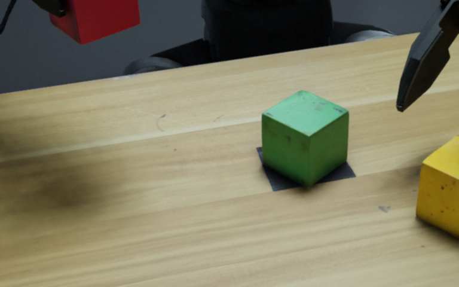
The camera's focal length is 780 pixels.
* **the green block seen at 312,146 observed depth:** 474 mm
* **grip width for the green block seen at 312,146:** 55 mm
